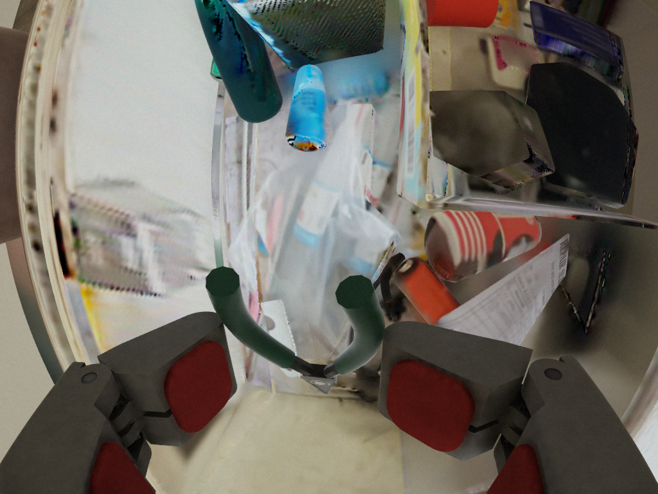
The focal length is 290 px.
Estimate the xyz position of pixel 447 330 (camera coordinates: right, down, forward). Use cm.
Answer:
(4.1, 2.9, 9.3)

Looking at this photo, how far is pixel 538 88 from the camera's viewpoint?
0.124m

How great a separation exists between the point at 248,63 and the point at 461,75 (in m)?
0.129

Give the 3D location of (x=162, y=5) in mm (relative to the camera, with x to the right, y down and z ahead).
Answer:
(-94, -137, 107)

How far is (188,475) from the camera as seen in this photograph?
0.471ft

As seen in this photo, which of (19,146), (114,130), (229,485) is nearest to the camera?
(19,146)

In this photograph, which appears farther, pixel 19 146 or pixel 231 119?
pixel 231 119

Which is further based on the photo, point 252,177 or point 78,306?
point 252,177

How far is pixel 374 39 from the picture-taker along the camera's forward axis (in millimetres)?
154

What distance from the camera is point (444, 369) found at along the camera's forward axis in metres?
0.073

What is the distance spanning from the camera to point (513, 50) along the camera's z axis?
13.6 cm

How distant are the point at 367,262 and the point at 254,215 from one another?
0.089m

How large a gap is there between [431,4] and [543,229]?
186 mm

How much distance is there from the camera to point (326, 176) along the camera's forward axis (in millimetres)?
198

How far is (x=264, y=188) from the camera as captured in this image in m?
0.205

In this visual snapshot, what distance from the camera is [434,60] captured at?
14.6 cm

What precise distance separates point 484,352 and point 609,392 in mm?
301
